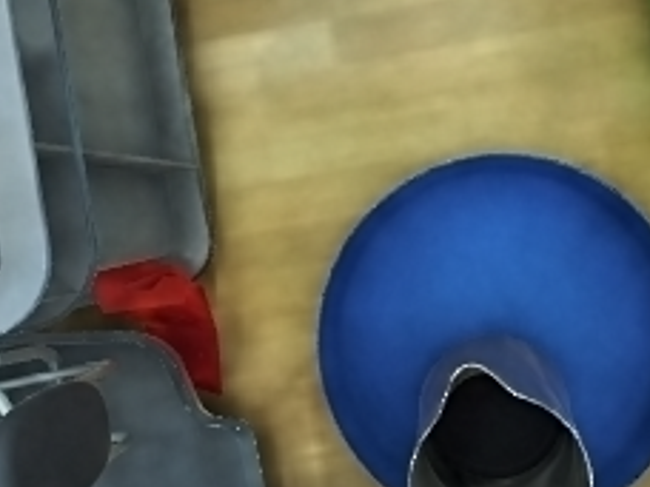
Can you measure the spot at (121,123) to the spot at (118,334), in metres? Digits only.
0.099

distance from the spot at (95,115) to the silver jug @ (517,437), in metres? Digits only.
0.248

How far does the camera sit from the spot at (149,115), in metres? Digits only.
0.317

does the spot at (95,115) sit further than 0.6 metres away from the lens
No.

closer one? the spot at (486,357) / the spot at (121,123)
spot at (486,357)

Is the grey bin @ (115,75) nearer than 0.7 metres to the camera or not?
Yes.

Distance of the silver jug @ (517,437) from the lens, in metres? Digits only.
0.284

